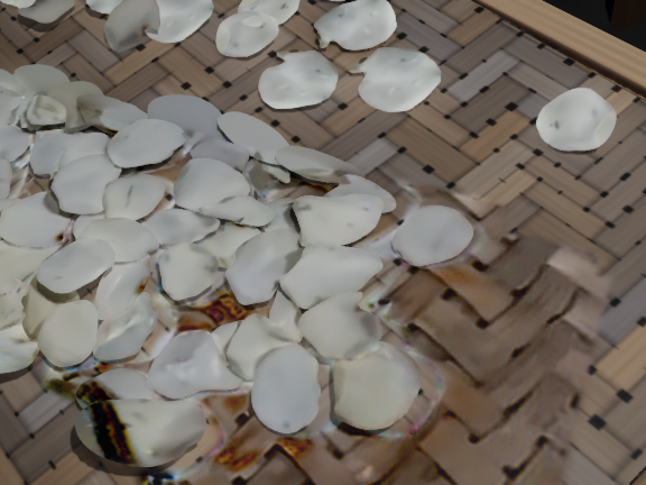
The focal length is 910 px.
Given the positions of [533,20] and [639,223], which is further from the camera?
[533,20]

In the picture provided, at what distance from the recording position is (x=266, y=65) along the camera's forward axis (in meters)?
0.63

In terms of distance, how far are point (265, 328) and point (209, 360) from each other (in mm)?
35

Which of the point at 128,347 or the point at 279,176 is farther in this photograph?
the point at 279,176

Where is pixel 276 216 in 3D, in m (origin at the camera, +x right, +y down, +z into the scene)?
(-0.028, -0.016, 0.538)

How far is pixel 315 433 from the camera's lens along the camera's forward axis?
1.495ft

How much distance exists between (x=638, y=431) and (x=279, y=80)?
0.32m

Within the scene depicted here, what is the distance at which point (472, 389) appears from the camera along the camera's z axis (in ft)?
1.50

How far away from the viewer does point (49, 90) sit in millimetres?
649

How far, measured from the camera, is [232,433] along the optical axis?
464 millimetres

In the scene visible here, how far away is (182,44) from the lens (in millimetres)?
653

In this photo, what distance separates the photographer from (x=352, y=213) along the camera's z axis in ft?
1.73

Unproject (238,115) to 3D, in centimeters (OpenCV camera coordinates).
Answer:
(-5.6, -8.4, 59.7)

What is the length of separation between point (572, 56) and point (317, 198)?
19.8cm

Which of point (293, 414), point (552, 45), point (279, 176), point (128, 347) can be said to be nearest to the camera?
point (293, 414)

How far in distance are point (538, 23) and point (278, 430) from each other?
32.7 centimetres

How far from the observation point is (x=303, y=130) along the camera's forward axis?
1.917ft

